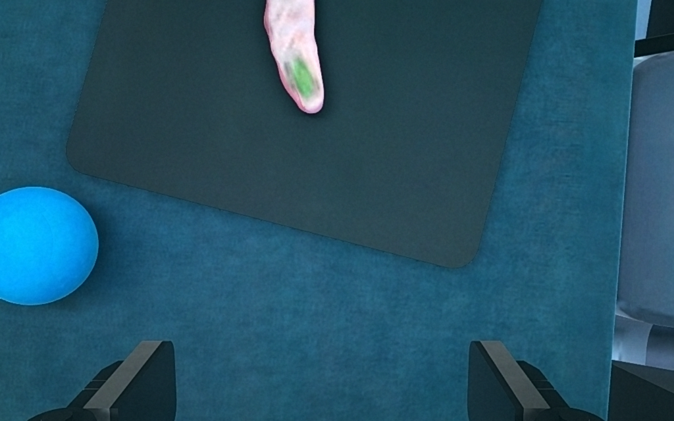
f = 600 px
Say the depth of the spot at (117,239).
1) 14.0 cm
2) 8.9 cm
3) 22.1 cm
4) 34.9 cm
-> 4)
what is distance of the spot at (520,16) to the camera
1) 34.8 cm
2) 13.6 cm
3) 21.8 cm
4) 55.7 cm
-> 1)
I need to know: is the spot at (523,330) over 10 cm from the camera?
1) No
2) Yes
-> 2)
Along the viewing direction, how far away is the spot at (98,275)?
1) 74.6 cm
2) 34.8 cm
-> 2)
